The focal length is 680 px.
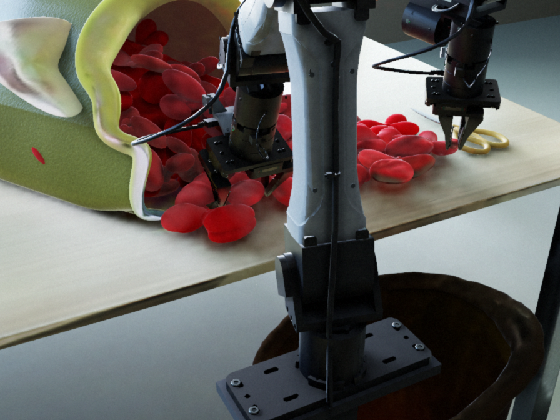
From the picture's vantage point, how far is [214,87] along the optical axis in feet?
3.619

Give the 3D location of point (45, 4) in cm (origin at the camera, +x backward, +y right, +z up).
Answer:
(-101.1, -34.8, 30.5)

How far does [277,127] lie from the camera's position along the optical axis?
104.5 centimetres

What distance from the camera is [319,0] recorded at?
0.538 m

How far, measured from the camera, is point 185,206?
91.0cm

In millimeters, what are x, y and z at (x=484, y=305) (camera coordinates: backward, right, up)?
(-1069, 317, -149)

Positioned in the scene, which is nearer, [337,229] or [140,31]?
[337,229]

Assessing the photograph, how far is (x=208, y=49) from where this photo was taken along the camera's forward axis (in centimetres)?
124.5

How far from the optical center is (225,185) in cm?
88.6

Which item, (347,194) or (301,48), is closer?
(301,48)

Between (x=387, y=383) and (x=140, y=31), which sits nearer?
(x=387, y=383)

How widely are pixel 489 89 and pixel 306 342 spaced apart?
1.763ft

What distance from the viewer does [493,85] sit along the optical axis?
0.994 metres

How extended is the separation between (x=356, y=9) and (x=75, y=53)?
1.702ft

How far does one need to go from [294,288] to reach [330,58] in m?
0.202

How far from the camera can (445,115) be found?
3.231 ft

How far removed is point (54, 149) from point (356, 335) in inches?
21.53
